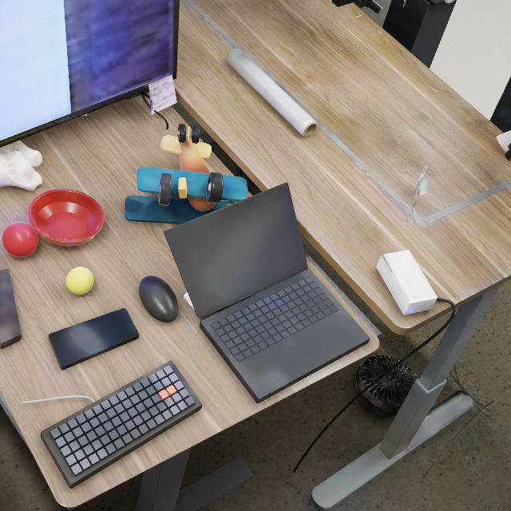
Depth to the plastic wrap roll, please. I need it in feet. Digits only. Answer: 7.9
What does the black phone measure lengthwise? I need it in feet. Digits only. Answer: 0.6
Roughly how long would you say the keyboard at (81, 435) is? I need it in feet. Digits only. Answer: 1.0
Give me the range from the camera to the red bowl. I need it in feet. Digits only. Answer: 6.8
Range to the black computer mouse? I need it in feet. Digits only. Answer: 6.2
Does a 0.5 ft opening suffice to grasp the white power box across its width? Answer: yes
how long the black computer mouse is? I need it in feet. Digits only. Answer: 0.4
